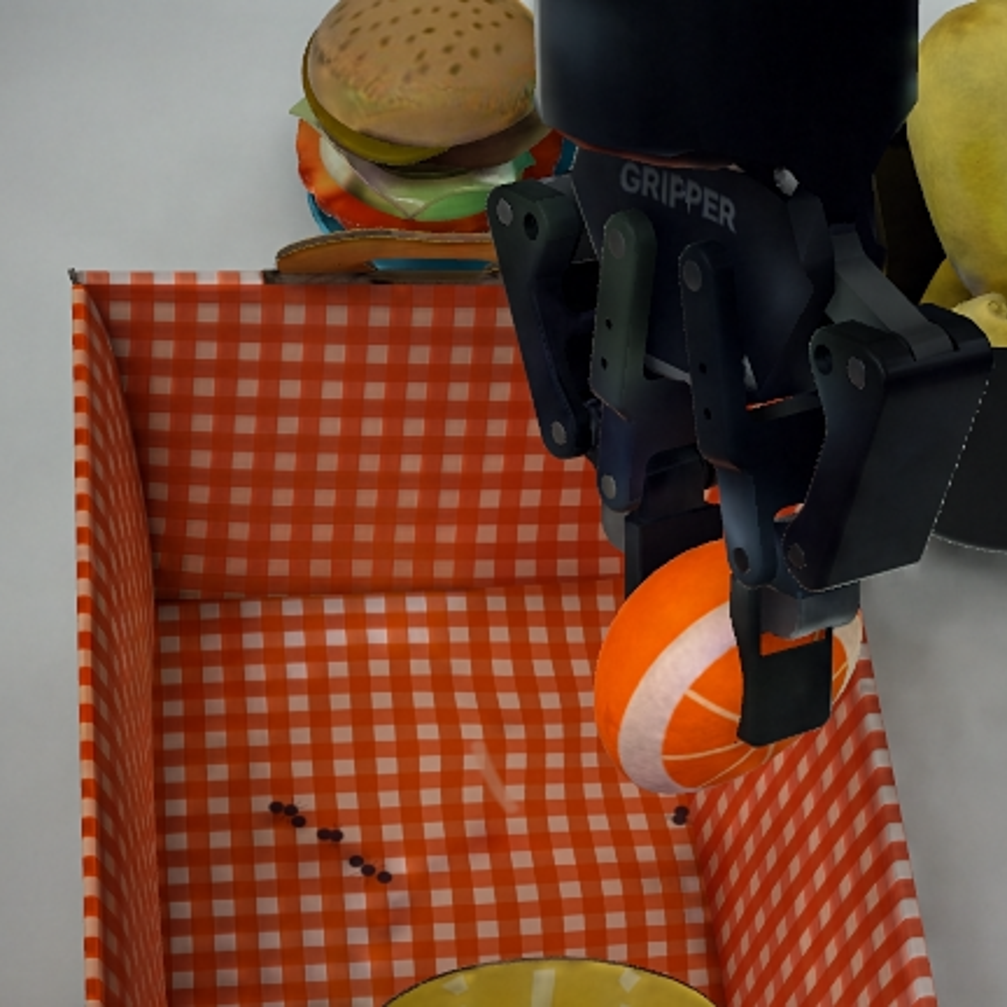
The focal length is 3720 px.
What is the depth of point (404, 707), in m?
0.94
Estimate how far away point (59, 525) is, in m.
1.01
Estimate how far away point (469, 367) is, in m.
0.94
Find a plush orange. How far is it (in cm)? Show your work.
Pixel: (646, 728)
Opposite edges: (641, 585), (719, 785)
Apparent span = √((719 − 641)² + (785 − 585)²) = 215 px
Physical span ≈ 4.5 cm
Distance = focal length × physical span / apparent span = 3720 × 4.5 / 215 = 77.9 cm
